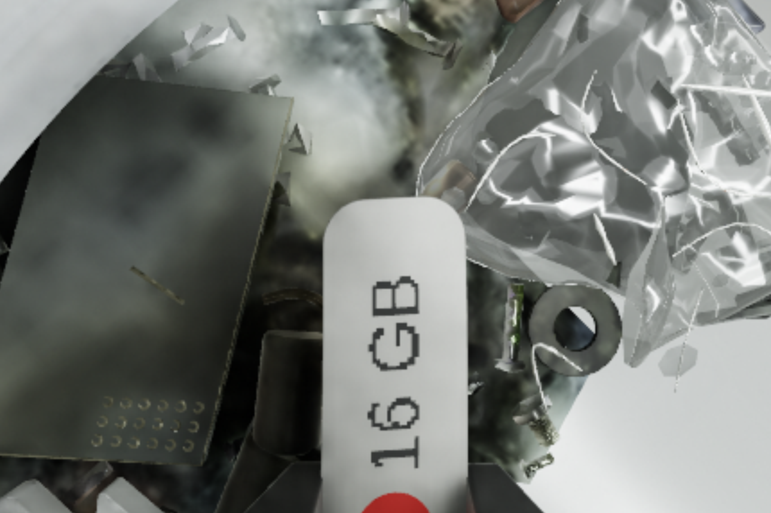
[request] What would it take, sideways and vertically, for the arm to point at the circuit board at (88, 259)?
Options: 4.0cm to the left, then 2.6cm up | 4.0cm to the right, then 2.6cm up | 4.0cm to the left, then 2.6cm down | 4.0cm to the right, then 2.6cm down
[reply] 4.0cm to the left, then 2.6cm up
[request] How far forward along the gripper's axis does the circuit board sit relative to the gripper's fingertips (cm)?
[reply] 1.4cm
